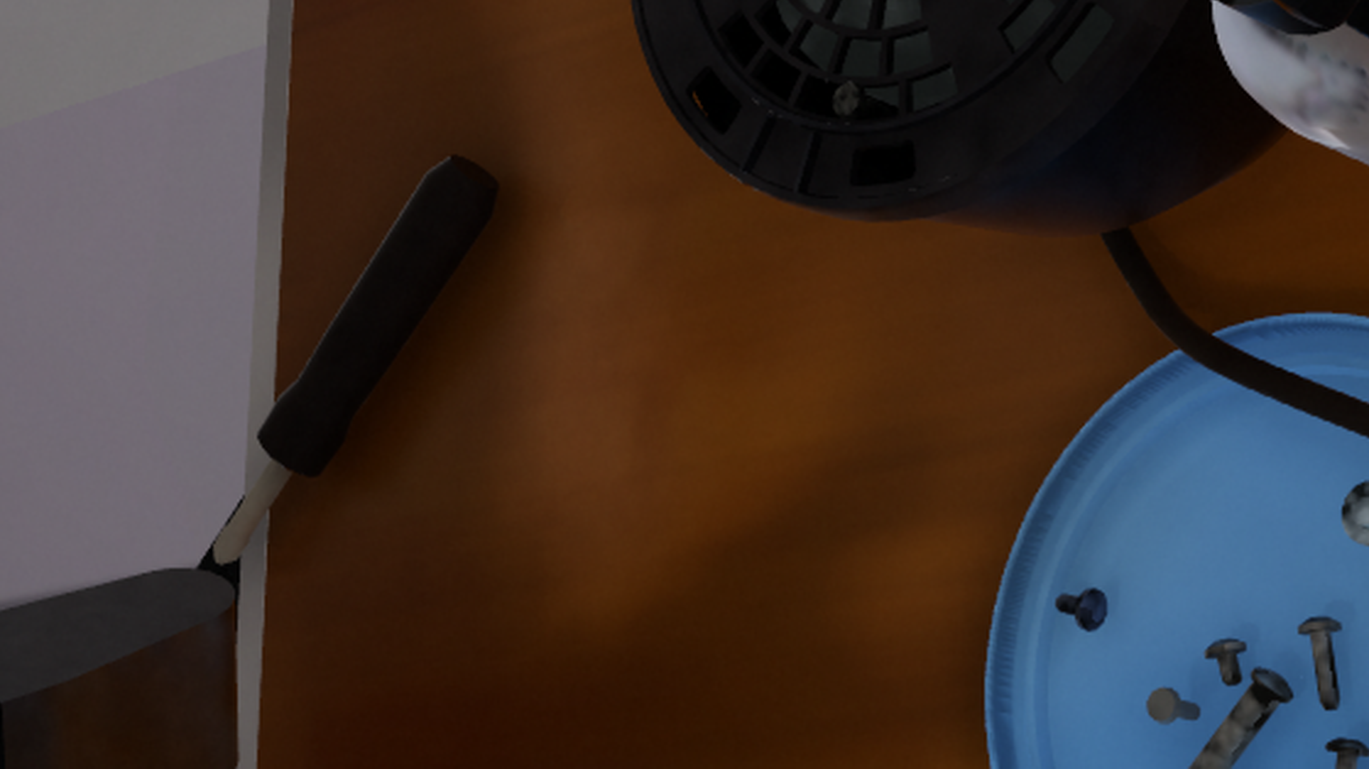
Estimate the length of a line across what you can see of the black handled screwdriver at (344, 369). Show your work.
Real span ≈ 11.3 cm
Opposite edges: (218, 562), (479, 164)
Span in the image = sqrt((479 - 218)^2 + (562 - 164)^2) = 476 px
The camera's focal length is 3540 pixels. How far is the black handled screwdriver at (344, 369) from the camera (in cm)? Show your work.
Distance = focal length * real span / span in the image = 3540 * 11.3 / 476 = 84.0 cm
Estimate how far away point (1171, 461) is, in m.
0.655
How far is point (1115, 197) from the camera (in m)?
0.624
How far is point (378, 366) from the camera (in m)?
0.798
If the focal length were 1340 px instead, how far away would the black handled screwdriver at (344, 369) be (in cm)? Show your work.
Distance = focal length * real span / span in the image = 1340 * 11.3 / 476 = 31.8 cm
